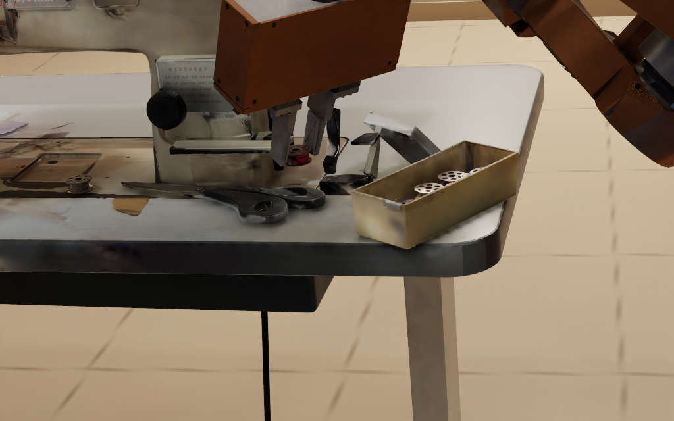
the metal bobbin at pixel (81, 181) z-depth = 1.26 m.
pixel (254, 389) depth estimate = 2.44 m.
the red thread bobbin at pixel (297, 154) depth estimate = 1.10 m.
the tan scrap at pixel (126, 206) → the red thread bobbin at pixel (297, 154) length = 0.20 m.
